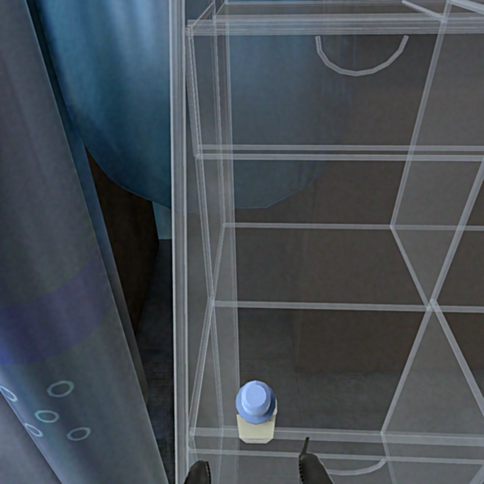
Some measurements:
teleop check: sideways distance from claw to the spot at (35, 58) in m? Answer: Left 0.073 m
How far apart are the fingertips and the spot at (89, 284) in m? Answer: 0.119 m
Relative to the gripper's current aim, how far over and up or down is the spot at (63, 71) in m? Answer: Left 0.106 m; up 0.089 m
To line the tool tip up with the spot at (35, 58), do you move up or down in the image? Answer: Up
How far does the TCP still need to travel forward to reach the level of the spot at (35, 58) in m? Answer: 0.081 m
